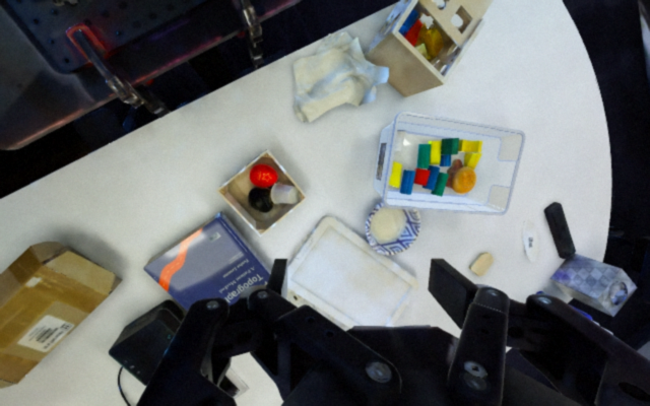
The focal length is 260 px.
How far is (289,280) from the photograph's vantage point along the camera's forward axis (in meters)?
0.624

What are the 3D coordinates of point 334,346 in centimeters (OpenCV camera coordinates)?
(0.3, 4.1, 7.5)

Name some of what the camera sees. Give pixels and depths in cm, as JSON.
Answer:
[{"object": "white rectangular container", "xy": [344, 262], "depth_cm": 65.6}, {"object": "checkered box", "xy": [591, 274], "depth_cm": 79.8}, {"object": "brown cardboard box", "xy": [57, 292], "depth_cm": 48.7}, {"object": "wooden shape sorter box", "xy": [399, 58], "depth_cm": 50.7}, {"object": "crumpled sheet", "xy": [326, 84], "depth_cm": 55.8}, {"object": "clear bin", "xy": [489, 195], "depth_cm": 66.8}]

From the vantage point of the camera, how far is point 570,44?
2.338 ft

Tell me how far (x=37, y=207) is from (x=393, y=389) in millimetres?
723

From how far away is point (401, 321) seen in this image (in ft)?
2.521

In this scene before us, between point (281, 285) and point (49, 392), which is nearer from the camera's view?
point (281, 285)

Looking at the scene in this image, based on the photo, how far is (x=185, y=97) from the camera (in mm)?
1175

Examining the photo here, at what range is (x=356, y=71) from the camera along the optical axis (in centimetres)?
55.4

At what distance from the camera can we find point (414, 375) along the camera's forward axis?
7.4cm

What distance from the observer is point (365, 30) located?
1.906 feet

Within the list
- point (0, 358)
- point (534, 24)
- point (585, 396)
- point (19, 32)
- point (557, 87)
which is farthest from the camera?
point (557, 87)

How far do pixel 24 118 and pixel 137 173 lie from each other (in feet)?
0.606

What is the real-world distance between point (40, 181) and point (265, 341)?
25.81 inches

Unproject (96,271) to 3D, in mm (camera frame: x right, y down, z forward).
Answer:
(-440, 132, 505)

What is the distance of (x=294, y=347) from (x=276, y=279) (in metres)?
0.043

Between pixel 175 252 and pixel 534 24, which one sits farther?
pixel 534 24

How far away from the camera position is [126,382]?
0.614 m
